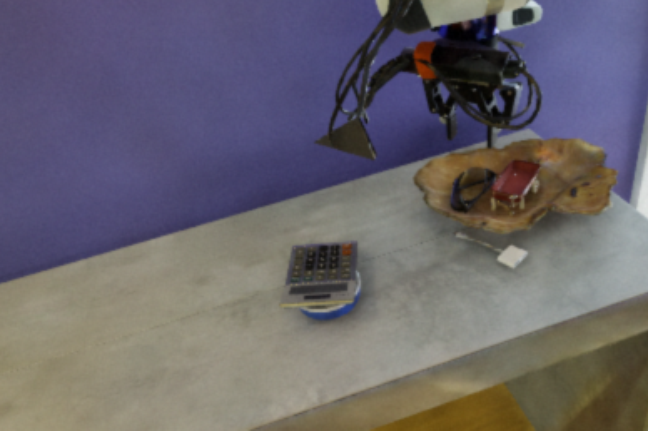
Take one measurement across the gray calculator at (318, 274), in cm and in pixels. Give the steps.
True size ≈ 10.0 cm
Edges: (287, 276), (357, 272)
Size in pixels = √((357 − 287)² + (276 − 272)²) = 70 px
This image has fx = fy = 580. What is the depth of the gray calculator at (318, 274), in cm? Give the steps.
Distance from the camera = focal length × true size / size in pixels = 580 × 10.0 / 70 = 82.9 cm
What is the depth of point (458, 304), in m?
0.802
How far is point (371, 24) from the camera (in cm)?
97.9
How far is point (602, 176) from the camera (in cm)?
91.0
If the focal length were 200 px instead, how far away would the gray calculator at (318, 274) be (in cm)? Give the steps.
Distance from the camera = focal length × true size / size in pixels = 200 × 10.0 / 70 = 28.6 cm
